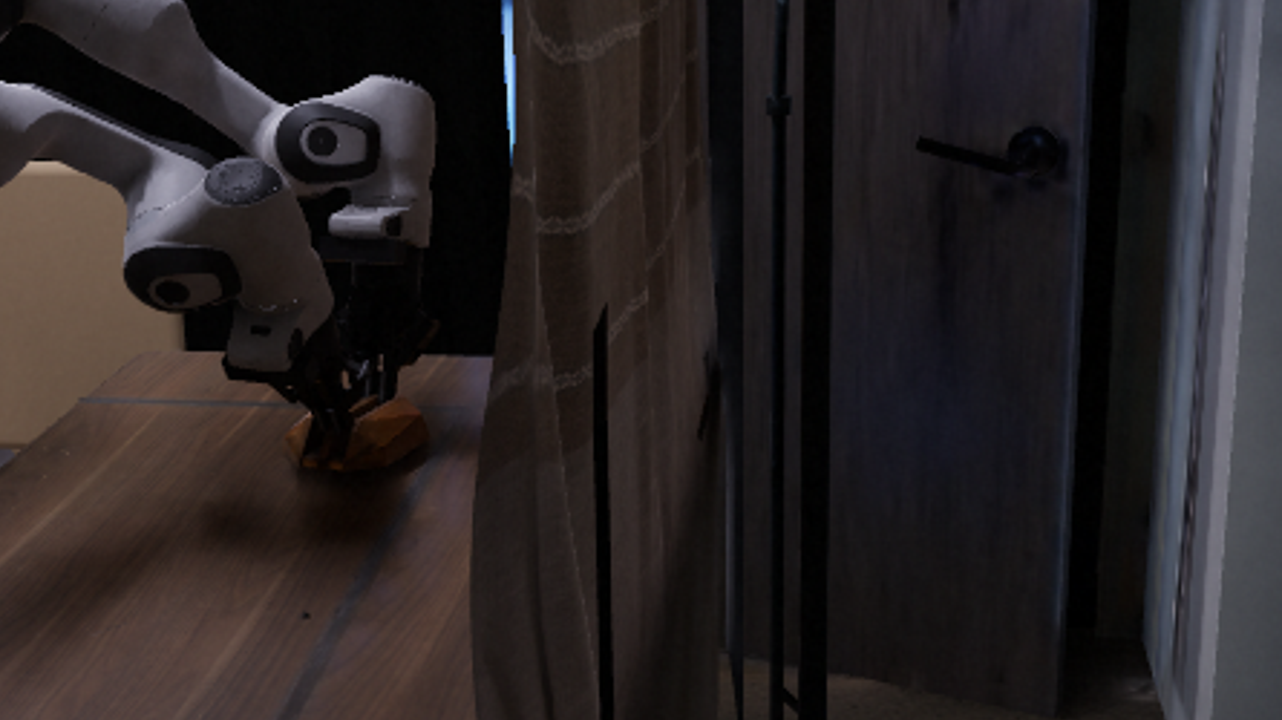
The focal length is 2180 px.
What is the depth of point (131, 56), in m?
2.257
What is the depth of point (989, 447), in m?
3.564
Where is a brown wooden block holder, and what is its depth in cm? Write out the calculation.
Pixel: (407, 430)
Opposite edges: (282, 454), (423, 419)
Size in pixels = √((423 - 282)² + (454 - 419)²) = 145 px
Physical size ≈ 15.4 cm
Depth = focal length · physical size / size in pixels = 2180 · 15.4 / 145 = 231.5 cm
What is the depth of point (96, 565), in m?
2.058
